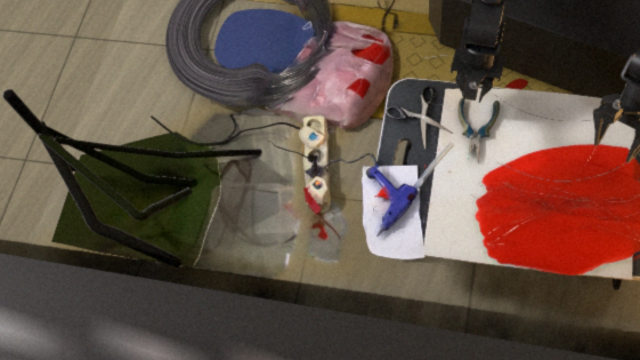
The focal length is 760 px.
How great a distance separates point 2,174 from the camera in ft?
6.651

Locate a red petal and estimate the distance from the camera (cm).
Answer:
[621,180], 155.2 cm

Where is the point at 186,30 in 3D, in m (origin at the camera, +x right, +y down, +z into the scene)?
(-0.369, -0.413, 2.105)

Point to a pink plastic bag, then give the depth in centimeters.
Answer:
[358, 50], 200.7 centimeters

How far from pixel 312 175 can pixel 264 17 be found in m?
0.520

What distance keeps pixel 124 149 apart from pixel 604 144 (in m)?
1.094

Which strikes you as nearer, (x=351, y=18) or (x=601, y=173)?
(x=601, y=173)

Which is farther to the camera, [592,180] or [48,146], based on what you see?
[48,146]

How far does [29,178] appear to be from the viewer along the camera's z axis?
2013mm

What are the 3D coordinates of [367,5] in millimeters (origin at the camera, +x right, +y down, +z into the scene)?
(135, -491, 2132)

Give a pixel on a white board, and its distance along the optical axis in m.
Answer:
(461, 242), 1.537 m

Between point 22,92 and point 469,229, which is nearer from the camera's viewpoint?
point 469,229

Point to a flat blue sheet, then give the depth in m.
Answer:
[273,48], 2.049 m

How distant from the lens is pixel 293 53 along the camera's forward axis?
202.8 centimetres

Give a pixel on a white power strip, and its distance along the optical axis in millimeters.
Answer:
(317, 181), 1847 millimeters

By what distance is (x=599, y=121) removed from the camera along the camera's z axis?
1.438 m

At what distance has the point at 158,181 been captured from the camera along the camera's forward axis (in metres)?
1.883

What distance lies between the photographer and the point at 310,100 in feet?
6.415

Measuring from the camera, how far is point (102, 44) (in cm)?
217.7

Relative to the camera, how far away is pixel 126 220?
1.928m

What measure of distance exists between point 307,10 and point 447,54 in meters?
0.408

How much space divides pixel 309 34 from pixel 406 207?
0.711 meters
